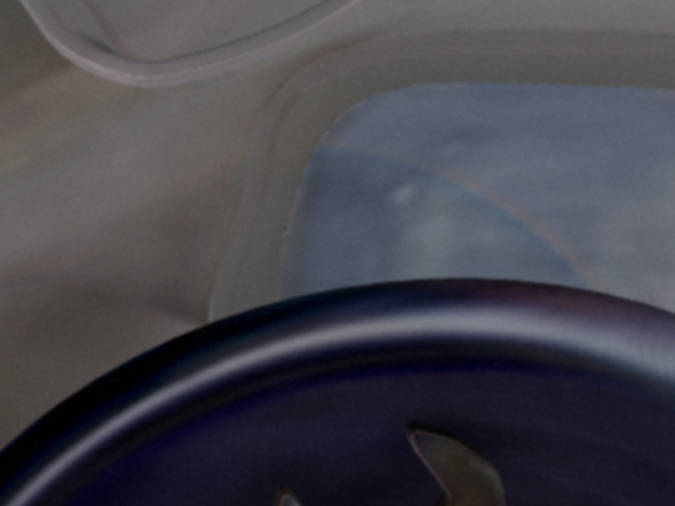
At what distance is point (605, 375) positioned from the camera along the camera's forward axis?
251 mm

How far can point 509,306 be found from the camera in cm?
25.6

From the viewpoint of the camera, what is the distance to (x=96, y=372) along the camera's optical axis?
399 mm

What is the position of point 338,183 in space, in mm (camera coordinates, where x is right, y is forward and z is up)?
(0, 411, 25)

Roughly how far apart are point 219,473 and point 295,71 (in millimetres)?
189

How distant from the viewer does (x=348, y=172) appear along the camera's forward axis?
1.352 ft

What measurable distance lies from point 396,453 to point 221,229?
139mm

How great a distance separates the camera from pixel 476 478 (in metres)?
0.281

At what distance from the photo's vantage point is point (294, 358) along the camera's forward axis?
0.836 feet

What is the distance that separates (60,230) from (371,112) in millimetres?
119

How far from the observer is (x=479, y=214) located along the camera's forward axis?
410 millimetres

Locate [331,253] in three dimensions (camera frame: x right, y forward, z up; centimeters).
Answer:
(-0.2, 40.6, 0.0)

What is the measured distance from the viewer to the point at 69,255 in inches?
16.01

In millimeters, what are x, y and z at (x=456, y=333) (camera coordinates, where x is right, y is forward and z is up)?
(27, 254, -18)

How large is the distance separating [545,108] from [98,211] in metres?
0.166

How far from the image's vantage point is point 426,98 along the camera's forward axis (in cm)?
41.9
